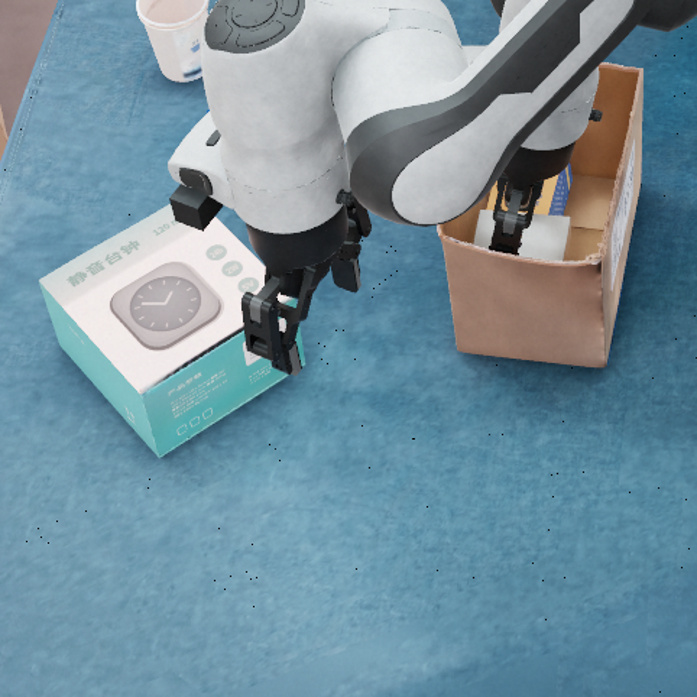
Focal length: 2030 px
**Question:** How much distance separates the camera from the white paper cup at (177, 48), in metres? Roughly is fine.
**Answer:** ~2.1 m

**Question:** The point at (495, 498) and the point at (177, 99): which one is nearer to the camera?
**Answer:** the point at (495, 498)

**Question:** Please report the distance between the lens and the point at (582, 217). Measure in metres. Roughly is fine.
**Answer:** ~1.9 m

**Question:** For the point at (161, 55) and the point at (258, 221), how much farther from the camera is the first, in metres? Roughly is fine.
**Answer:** ~0.6 m

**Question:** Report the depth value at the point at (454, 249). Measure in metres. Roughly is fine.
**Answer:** ~1.7 m

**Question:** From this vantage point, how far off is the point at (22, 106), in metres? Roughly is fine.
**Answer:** ~2.1 m

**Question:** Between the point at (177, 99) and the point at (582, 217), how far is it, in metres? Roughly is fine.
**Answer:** ~0.5 m

